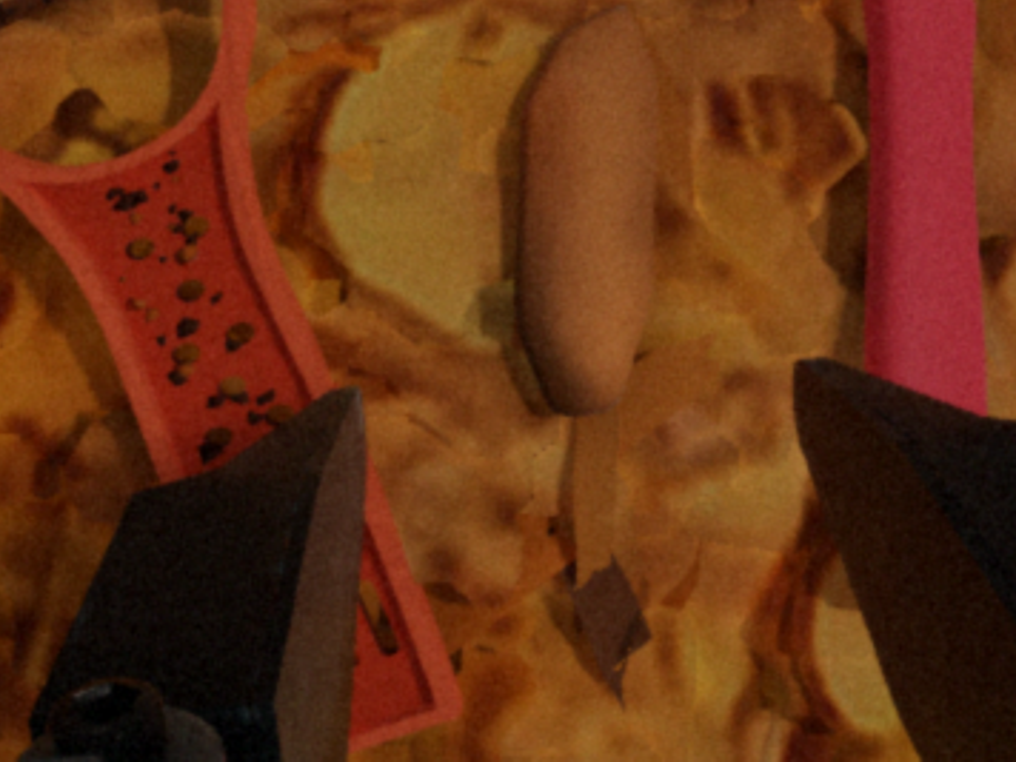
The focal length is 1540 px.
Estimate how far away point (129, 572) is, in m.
0.091
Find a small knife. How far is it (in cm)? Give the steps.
Location: (934, 323)
Edges: (868, 76), (972, 75)
Size in the image = sqrt((972 - 868)^2 + (76 - 75)^2) = 104 px
Actual size ≈ 1.6 cm
Distance = focal length * actual size / size in the image = 1540 * 1.6 / 104 = 23.7 cm
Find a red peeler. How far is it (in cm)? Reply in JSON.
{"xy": [109, 206], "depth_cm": 20.1}
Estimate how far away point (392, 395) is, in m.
0.207
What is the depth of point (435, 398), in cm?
20.7
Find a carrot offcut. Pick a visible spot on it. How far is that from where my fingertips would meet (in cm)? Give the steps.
Where the fingertips would meet: at (579, 401), depth ≈ 13.8 cm
Carrot offcut: at (595, 109), depth ≈ 21.0 cm
Forward = object depth - fingertip depth = 21.0 - 13.8 = 7.2 cm
Right of the fingertips ≈ 0.6 cm
Down from the fingertips ≈ -3.3 cm
Distance = sqrt(forward^2 + right^2 + down^2) = sqrt(7.2^2 + 0.6^2 + (-3.3)^2) = 7.9 cm
